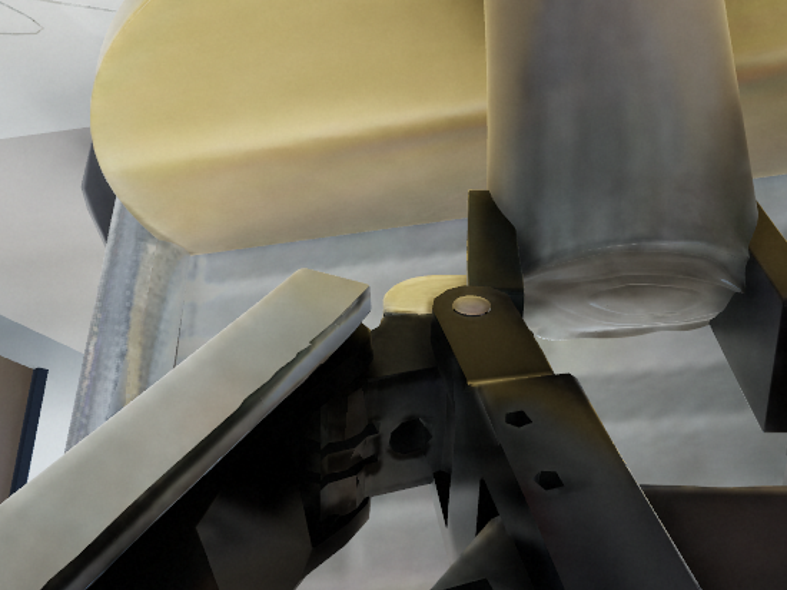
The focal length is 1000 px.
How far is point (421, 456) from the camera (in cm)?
12.4
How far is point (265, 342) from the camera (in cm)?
10.4
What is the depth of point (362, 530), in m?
0.253
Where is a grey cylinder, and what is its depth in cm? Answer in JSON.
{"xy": [591, 80], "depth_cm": 15.0}
